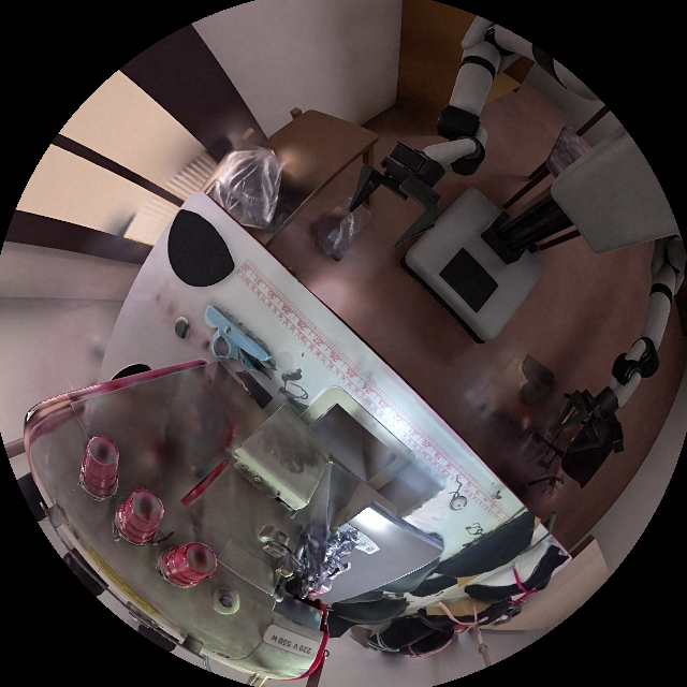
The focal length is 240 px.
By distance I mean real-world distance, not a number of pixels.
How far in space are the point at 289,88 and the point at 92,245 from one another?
0.822 m

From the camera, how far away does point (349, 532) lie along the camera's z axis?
0.564ft

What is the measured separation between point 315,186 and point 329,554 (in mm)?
705

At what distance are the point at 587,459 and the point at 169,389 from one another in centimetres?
145.6

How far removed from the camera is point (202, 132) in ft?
1.463

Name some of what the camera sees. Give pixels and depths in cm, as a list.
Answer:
- dark navy fabric (507, 546): 25.4 cm
- wooden stool (310, 162): 52.7 cm

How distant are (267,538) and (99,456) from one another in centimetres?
12.7

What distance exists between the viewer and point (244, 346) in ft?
0.875

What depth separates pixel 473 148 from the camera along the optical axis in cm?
23.1

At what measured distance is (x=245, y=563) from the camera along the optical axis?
0.107 m

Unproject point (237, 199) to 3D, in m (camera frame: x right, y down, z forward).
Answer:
(-0.262, -0.358, 0.493)

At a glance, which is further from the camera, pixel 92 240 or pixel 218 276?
pixel 92 240

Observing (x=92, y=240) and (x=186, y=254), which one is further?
(x=92, y=240)

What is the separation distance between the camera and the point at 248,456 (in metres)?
0.174

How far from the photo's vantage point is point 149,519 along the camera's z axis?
61 millimetres

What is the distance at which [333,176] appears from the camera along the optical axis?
0.534 m

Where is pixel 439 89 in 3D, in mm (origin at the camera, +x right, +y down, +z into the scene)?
(445, -1177, 623)

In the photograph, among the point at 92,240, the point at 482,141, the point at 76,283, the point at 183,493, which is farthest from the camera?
the point at 76,283
